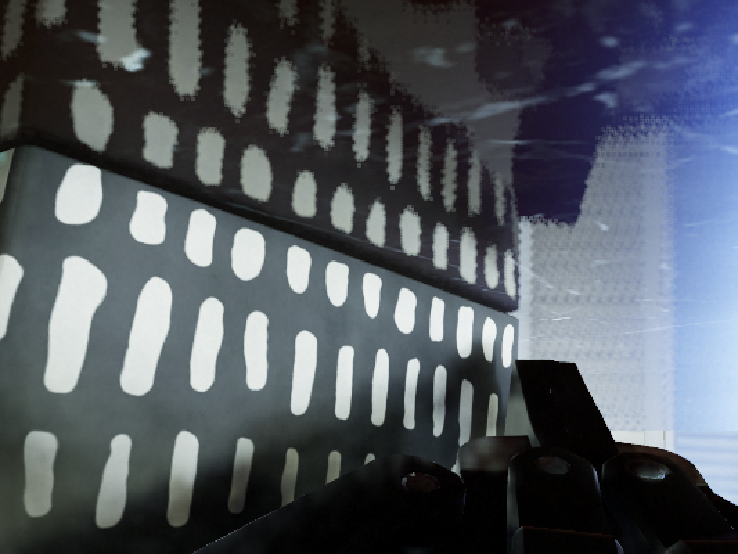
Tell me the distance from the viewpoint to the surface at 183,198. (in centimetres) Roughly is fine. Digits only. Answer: 13
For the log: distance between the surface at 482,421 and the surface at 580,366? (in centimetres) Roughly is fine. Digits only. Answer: 8
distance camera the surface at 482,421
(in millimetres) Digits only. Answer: 174
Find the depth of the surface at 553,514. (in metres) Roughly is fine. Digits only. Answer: 0.11
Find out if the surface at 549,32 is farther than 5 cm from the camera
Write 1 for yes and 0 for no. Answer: 1
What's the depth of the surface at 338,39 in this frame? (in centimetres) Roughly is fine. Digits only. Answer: 8
